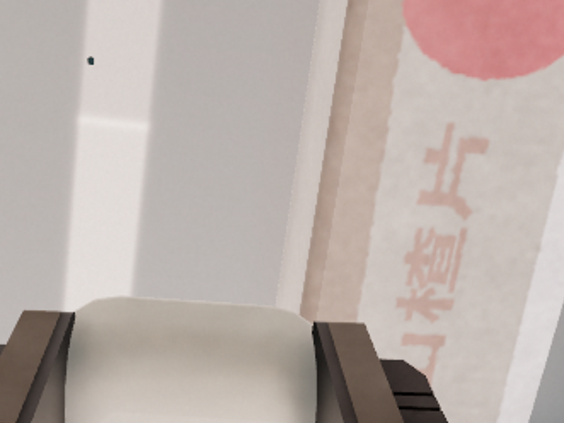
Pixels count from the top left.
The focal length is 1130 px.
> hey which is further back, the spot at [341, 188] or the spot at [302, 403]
the spot at [341, 188]
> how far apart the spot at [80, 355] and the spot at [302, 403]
~0.029 meters
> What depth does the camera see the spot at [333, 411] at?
It's roughly 0.133 meters from the lens.
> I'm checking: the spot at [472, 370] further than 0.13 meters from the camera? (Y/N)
Y
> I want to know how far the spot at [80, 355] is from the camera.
0.147 meters from the camera.
